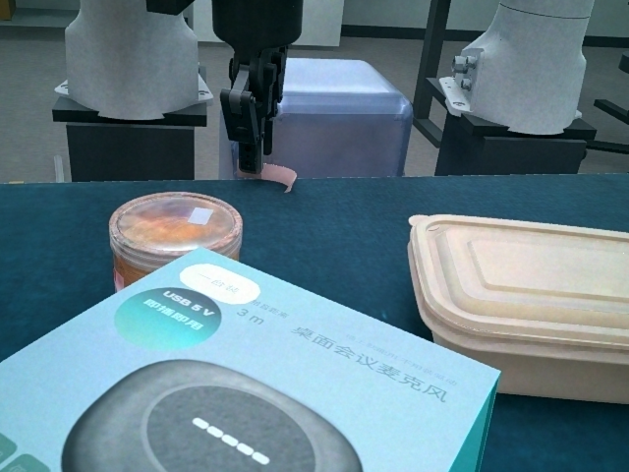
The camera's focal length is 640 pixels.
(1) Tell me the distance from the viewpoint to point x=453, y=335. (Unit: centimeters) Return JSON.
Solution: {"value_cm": 35.5}
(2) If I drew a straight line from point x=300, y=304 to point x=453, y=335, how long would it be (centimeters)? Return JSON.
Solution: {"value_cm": 10.5}
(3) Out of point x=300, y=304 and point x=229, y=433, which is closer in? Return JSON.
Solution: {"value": "point x=229, y=433"}
